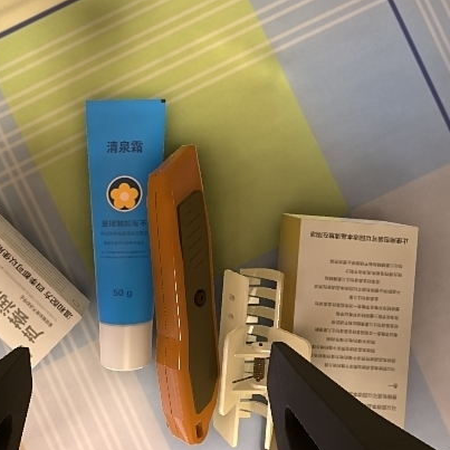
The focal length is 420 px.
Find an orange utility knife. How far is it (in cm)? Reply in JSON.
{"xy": [174, 261], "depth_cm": 20.5}
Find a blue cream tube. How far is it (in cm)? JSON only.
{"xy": [115, 218], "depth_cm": 22.0}
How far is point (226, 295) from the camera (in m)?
0.226
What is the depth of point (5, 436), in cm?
9.1
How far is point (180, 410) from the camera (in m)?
0.205
